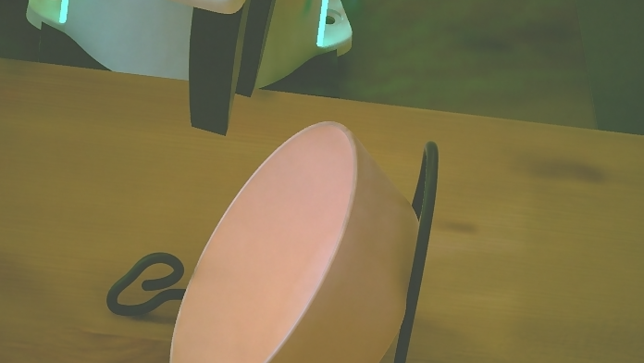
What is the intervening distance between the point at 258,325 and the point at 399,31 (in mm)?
512

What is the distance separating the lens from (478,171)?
1.262 metres

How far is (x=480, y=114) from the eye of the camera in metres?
1.568

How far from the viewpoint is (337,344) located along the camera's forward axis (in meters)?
1.040

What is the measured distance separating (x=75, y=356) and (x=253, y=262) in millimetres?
85

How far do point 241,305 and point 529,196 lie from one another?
179 millimetres

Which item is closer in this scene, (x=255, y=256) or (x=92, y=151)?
(x=255, y=256)

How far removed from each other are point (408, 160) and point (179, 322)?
0.180 metres

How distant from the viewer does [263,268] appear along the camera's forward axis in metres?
1.143

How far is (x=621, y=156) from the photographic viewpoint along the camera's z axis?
4.219 ft

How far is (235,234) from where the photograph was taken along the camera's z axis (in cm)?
114.2

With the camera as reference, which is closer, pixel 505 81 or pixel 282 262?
pixel 282 262

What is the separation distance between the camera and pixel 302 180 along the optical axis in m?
1.130

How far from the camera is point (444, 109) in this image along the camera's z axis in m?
1.567

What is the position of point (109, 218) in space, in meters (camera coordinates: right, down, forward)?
(-0.094, 0.016, 1.200)

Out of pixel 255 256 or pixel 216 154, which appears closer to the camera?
pixel 255 256

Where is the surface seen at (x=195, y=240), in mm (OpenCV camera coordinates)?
(-56, 26, 1196)
